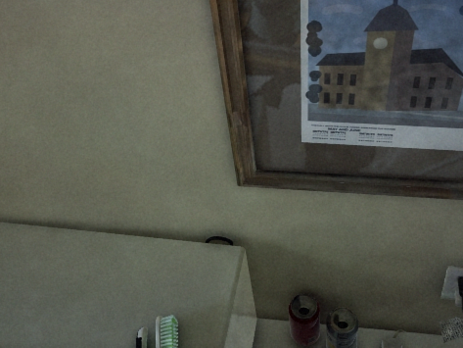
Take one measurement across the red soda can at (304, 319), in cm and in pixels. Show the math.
Real span ≈ 6.4 cm
Edge pixels: (289, 319), (320, 319)
Span in the image = 320 - 289 = 31 px
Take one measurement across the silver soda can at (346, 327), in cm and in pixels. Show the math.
Real span ≈ 6.3 cm
Edge pixels: (326, 327), (358, 327)
Span in the image = 358 - 326 = 32 px
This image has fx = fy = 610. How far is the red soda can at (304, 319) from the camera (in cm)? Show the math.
Distance = focal length · real span / span in the image = 610 · 6.4 / 31 = 125.9 cm
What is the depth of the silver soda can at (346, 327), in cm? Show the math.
Distance = focal length · real span / span in the image = 610 · 6.3 / 32 = 120.1 cm
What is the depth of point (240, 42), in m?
0.81
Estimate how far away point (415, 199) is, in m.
1.02
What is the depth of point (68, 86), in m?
0.93
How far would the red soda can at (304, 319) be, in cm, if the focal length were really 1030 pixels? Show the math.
Distance = focal length · real span / span in the image = 1030 · 6.4 / 31 = 212.6 cm
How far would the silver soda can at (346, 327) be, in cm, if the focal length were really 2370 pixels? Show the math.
Distance = focal length · real span / span in the image = 2370 · 6.3 / 32 = 466.6 cm
